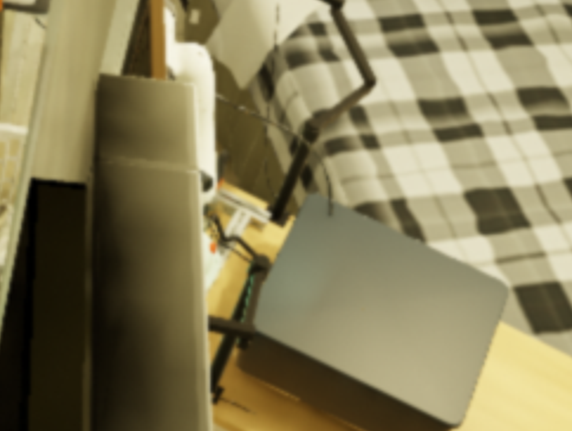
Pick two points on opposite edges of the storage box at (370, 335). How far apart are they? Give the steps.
True span ≈ 45.1 cm
Edges: (332, 416), (416, 239)
Span in pixels = √((416 - 332)² + (416 - 239)²) = 196 px
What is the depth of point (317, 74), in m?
3.96
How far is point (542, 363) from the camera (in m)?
3.39
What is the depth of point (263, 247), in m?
3.43
